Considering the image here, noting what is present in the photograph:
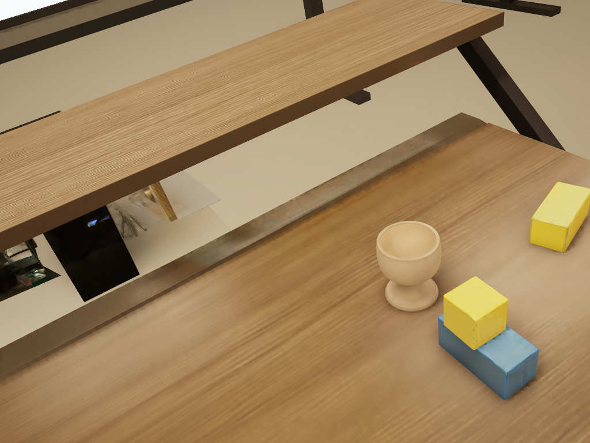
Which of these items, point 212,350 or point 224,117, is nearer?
point 212,350

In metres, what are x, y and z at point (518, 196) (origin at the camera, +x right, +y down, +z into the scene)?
(0.218, -0.024, 0.509)

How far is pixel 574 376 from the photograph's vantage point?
34.8 cm

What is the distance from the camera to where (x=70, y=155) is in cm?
45.6

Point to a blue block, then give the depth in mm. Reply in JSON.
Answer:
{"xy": [510, 357], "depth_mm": 334}

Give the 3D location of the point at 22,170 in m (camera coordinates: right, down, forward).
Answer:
(-0.235, -0.044, 0.449)

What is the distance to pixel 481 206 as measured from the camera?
1.665ft

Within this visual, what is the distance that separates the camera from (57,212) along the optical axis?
0.388m

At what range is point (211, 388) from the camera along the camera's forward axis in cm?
39.5

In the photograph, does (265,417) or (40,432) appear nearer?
(265,417)

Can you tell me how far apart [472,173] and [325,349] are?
268 millimetres

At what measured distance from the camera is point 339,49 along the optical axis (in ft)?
1.776

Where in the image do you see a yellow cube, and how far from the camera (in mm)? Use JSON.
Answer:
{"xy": [472, 314], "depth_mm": 330}

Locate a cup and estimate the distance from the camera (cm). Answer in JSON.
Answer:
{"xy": [400, 245], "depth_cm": 42.6}

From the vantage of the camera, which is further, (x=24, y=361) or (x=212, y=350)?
(x=24, y=361)

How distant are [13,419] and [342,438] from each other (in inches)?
10.17

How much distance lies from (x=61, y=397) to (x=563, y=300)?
1.309 ft

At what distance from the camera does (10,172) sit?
0.450 m

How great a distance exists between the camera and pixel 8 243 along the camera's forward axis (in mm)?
379

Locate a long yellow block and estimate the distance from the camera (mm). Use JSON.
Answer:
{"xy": [562, 202], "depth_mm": 447}

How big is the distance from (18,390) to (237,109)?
0.299 m
